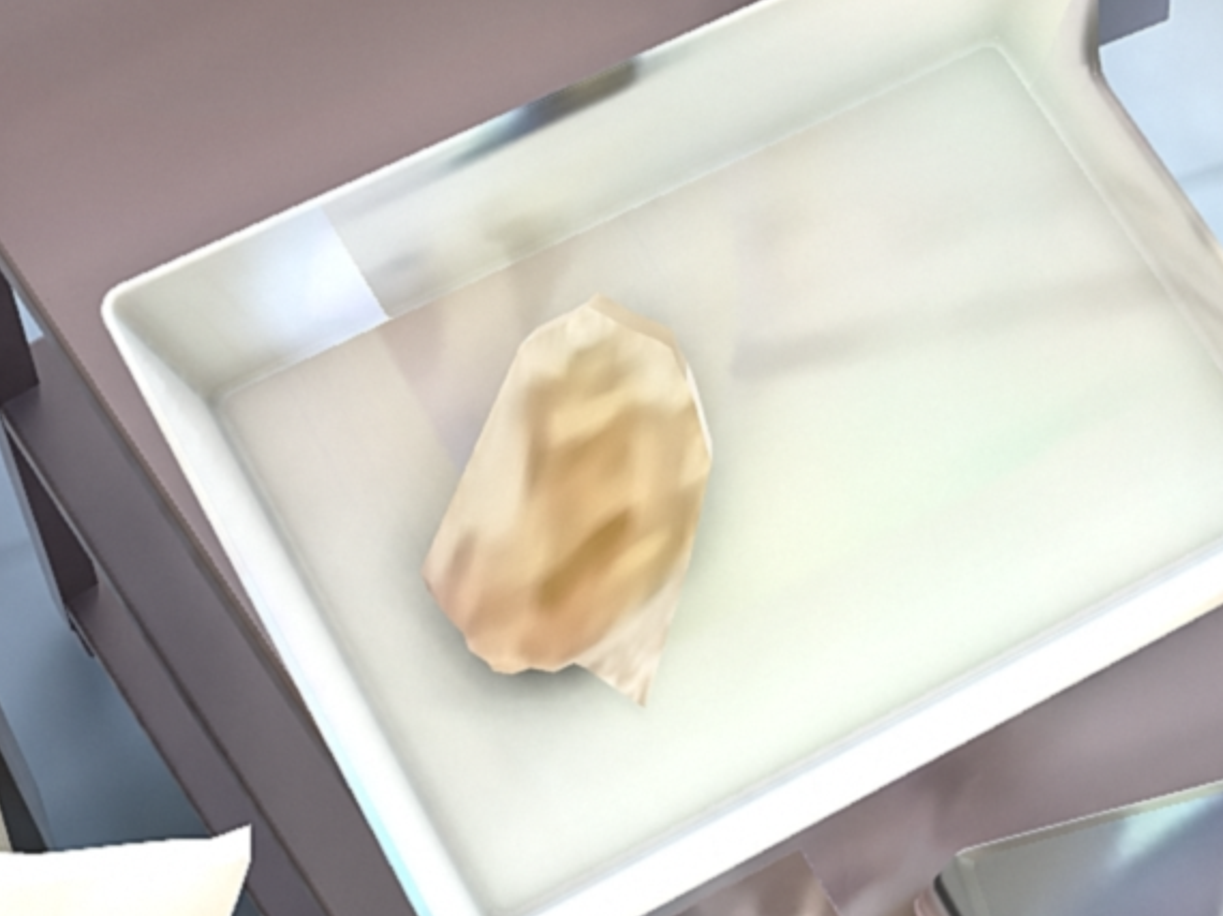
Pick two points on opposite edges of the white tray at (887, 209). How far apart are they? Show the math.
Real size ≈ 25.0 cm
Opposite edges: (615, 64), (971, 738)
Size in pixels = sqrt((971 - 615)^2 + (738 - 64)^2) = 762 px
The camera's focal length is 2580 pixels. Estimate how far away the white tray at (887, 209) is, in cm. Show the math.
Distance = focal length * real size / size in pixels = 2580 * 25.0 / 762 = 84.6 cm
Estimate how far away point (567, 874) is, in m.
0.796
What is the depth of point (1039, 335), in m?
0.879
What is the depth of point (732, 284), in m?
0.879
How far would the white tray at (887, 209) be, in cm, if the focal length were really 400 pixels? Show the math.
Distance = focal length * real size / size in pixels = 400 * 25.0 / 762 = 13.1 cm
